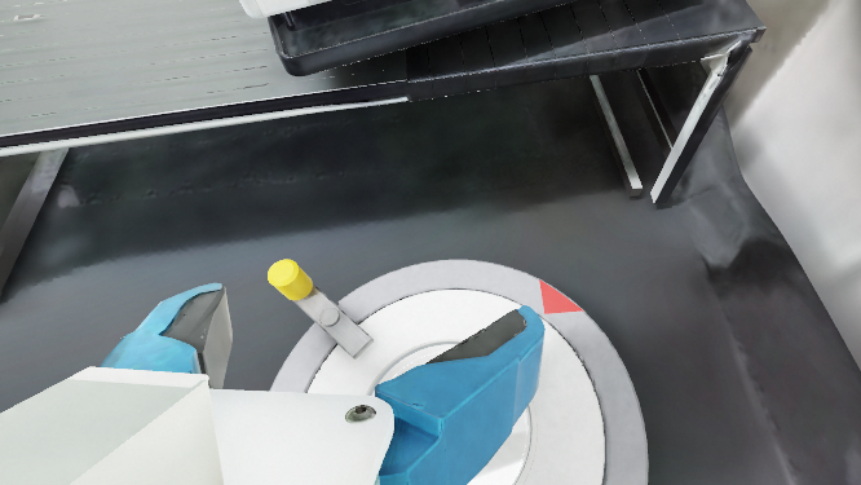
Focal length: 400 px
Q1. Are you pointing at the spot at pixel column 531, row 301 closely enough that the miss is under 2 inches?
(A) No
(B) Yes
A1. (A)

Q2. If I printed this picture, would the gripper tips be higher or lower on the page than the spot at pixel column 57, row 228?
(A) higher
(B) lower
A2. (B)

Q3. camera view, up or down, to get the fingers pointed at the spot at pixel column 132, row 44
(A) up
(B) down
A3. (A)

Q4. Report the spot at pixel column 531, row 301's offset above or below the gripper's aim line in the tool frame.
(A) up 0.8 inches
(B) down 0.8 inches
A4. (B)

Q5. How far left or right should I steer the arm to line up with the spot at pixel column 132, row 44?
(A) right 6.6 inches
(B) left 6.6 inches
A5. (B)

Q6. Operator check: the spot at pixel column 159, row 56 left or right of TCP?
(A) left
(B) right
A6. (A)

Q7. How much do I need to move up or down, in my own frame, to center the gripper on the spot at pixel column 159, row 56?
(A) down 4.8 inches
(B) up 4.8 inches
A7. (B)

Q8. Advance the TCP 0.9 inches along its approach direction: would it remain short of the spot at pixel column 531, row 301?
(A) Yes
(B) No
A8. (A)

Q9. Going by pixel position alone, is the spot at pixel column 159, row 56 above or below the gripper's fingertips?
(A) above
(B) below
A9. (A)

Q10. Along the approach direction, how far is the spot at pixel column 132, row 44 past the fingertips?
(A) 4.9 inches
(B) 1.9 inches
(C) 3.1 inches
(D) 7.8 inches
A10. (C)

